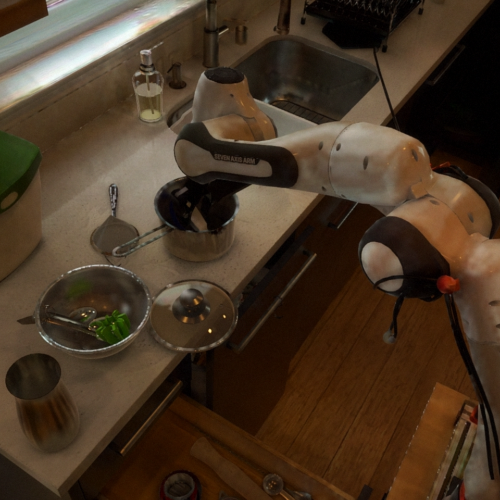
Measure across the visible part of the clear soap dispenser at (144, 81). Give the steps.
Actual size ≈ 7.6 cm
Edge pixels: (132, 81), (163, 82)
Apparent size = √((163 - 132)² + (82 - 81)²) = 31 px
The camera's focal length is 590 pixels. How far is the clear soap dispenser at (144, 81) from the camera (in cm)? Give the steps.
Depth = focal length · actual size / apparent size = 590 · 7.6 / 31 = 144.6 cm
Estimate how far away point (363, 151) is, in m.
0.77
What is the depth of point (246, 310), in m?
1.22
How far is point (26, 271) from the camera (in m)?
1.19
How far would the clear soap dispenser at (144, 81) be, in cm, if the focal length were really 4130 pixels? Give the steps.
Depth = focal length · actual size / apparent size = 4130 · 7.6 / 31 = 1012.5 cm
